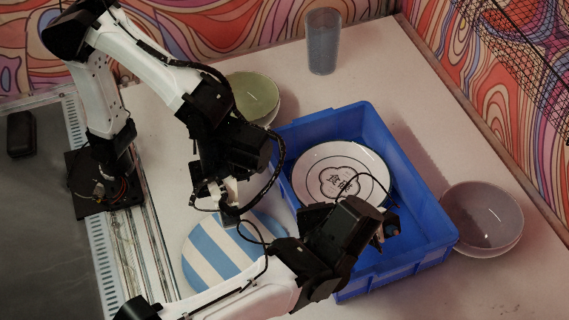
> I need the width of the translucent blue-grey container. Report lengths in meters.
0.07
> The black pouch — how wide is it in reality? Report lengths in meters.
0.05
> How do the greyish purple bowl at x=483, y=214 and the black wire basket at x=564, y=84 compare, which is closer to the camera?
black wire basket
